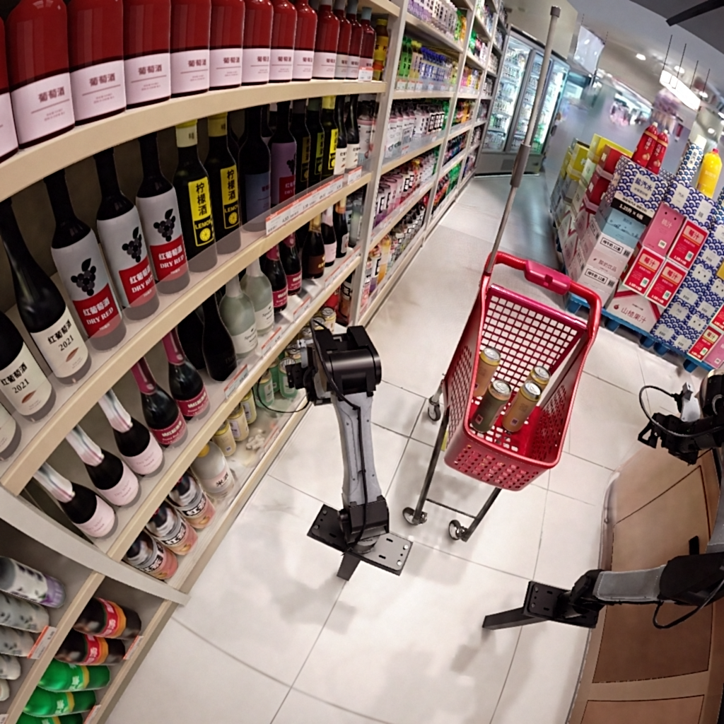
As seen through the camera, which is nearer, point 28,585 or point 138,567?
point 28,585

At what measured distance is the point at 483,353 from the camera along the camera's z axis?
0.98m

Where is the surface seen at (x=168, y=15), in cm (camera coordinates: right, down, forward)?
(-22.9, -40.9, 24.0)

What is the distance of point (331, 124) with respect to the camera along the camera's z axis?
763 mm

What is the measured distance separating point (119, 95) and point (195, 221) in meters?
0.24

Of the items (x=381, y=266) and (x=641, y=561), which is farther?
(x=381, y=266)

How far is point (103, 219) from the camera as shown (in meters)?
0.34

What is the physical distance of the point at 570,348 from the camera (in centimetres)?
92.0

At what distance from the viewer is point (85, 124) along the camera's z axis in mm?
250

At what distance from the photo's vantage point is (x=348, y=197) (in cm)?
121.4

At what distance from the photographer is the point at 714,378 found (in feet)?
1.38

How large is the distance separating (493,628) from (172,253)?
1.27 meters

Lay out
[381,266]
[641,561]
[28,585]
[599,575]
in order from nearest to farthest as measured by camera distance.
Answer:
[28,585] → [599,575] → [641,561] → [381,266]

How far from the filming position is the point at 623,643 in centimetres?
65.7

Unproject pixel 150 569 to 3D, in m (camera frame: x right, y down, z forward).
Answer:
(-0.508, 0.499, 0.666)

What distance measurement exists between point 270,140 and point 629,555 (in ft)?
5.23

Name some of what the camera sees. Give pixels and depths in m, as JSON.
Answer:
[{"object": "dark wine bottle", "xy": [255, 178], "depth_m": 0.587}, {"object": "red shopping cart", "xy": [546, 414], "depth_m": 0.932}]

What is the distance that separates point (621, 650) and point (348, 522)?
101.2 cm
